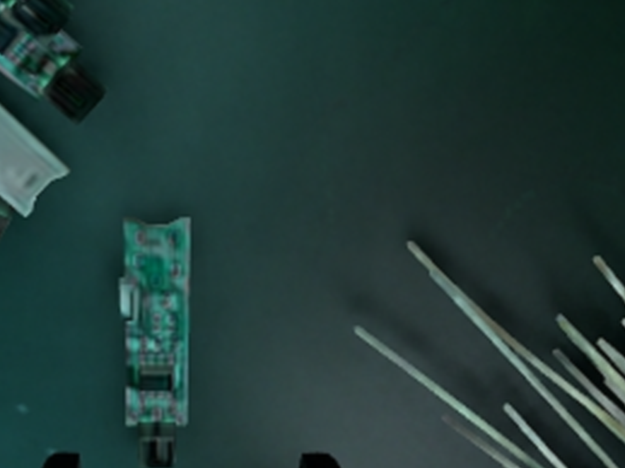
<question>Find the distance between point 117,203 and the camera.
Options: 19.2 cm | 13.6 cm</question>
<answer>13.6 cm</answer>
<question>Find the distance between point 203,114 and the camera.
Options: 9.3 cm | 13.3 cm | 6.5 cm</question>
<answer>13.3 cm</answer>
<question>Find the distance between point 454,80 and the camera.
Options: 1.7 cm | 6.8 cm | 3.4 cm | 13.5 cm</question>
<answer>13.5 cm</answer>
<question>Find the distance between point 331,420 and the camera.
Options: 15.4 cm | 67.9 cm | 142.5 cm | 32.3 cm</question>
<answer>15.4 cm</answer>
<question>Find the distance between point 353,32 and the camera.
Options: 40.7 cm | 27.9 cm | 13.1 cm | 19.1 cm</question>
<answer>13.1 cm</answer>
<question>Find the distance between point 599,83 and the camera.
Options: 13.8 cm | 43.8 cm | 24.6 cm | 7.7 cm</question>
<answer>13.8 cm</answer>
